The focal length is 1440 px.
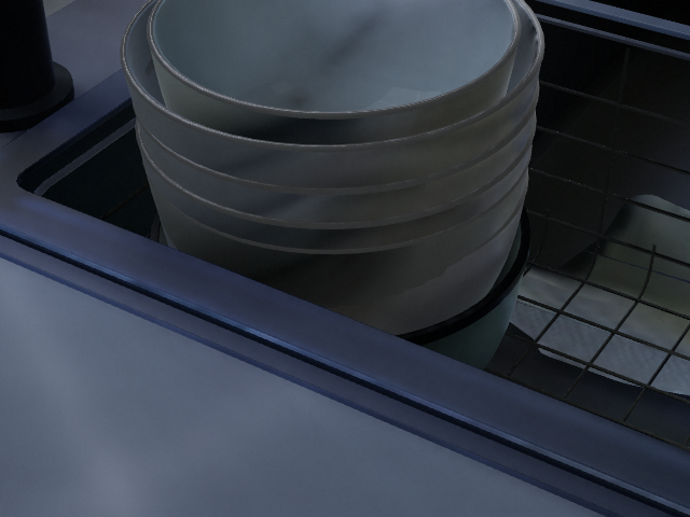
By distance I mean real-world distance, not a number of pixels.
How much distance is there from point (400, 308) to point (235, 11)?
0.410 ft

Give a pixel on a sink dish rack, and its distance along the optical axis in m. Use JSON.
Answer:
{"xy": [674, 464], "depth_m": 0.358}

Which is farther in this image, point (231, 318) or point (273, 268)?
point (273, 268)

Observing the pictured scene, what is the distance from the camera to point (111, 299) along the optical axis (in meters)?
0.42

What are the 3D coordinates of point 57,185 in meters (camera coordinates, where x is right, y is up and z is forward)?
(-0.101, 0.026, 0.503)

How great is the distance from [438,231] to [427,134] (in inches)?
1.45

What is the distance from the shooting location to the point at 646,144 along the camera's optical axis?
0.87m

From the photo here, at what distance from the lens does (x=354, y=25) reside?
515mm

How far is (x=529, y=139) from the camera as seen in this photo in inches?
18.18

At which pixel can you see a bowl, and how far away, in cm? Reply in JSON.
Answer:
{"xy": [424, 194], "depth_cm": 42.7}

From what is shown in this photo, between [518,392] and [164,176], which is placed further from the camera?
[164,176]

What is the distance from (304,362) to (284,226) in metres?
0.05

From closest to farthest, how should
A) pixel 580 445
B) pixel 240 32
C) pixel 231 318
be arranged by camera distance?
pixel 580 445
pixel 231 318
pixel 240 32

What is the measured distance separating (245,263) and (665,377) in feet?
1.04

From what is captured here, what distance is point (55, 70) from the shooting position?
51.8cm

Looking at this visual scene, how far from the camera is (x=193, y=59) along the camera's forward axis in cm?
48.8

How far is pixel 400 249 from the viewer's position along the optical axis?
436 millimetres

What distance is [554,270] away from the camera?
0.61 meters

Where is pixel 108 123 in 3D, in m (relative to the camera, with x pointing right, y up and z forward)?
(-0.085, 0.049, 0.516)
